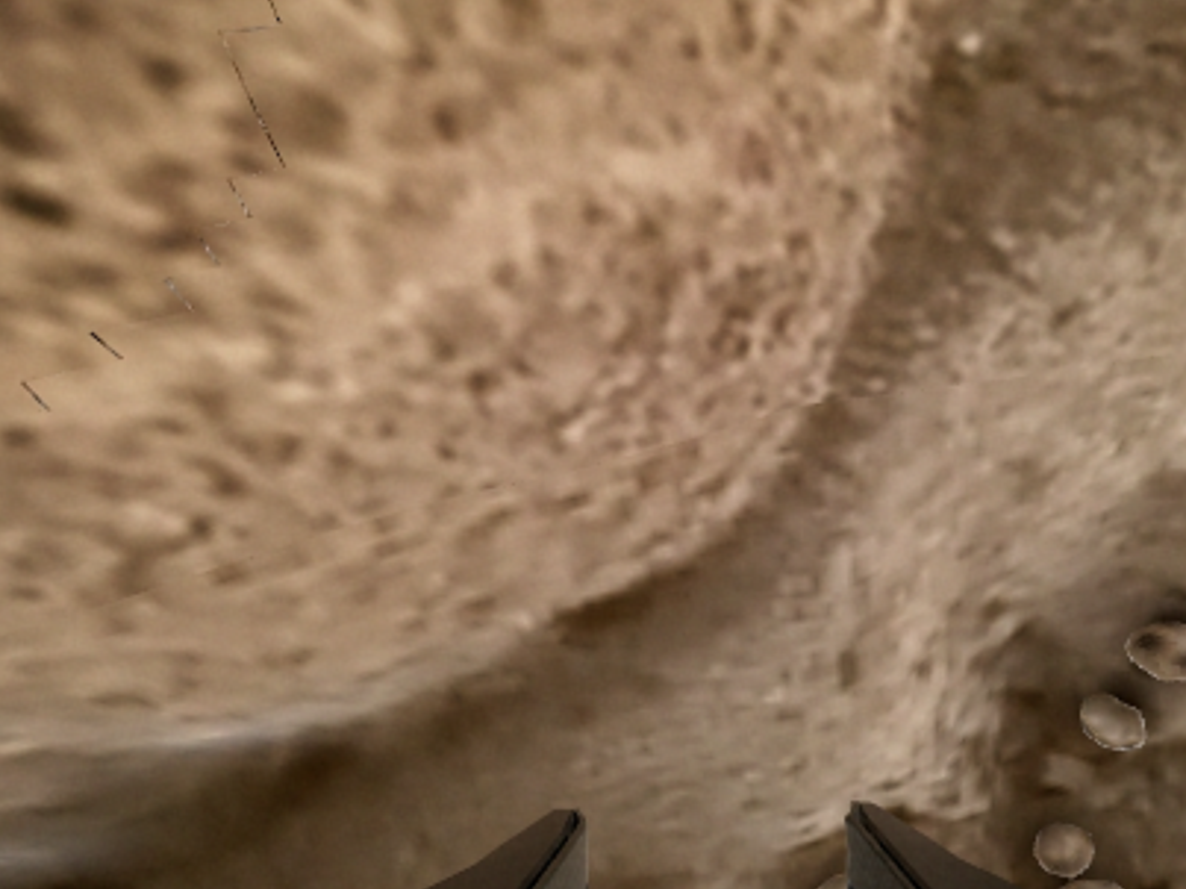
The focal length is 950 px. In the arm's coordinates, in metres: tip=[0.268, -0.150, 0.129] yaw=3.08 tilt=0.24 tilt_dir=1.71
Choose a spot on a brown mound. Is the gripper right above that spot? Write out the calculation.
Brown mound: pixel (634, 45)
Going straight down, the gripper lands at: (696, 525)
Offset right in the picture ≈ -0.011 m
Offset up in the picture ≈ 0.118 m
Picture right, in the arm's axes = (cos(yaw), sin(yaw)) = (cos(3.08), sin(3.08)) = (-0.998, 0.062)
Picture up, in the arm's axes = (-sin(yaw), cos(yaw)) = (-0.062, -0.998)
Move = offset right × picture right + offset up × picture up = -0.011 × (-0.998, 0.062) + 0.118 × (-0.062, -0.998) = (0.004, -0.118) m
Target = tip + move = (0.268, -0.150) + (0.004, -0.118) = (0.272, -0.268) m
Length of the move = √(0.004² + (-0.118)²) = 0.118 m
Lined up (within 0.02 m)? 0.118 ≥ 0.02, so no
